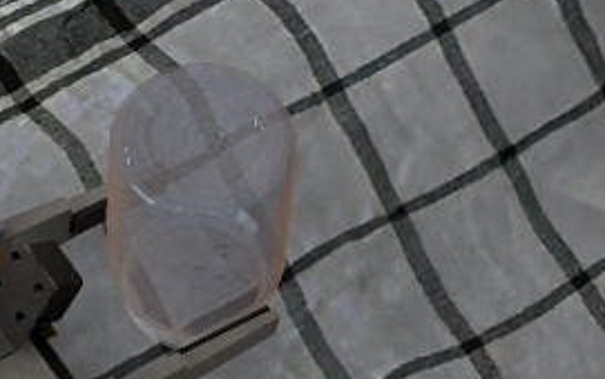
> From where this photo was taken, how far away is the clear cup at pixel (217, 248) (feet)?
4 feet.
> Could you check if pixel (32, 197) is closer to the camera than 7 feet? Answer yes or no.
Yes.
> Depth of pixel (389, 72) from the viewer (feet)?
4 feet.
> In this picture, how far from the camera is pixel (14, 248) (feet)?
4 feet.
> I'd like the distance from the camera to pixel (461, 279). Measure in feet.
4 feet.
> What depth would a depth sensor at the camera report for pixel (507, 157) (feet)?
4 feet.
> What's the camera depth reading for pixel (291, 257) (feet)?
4 feet.
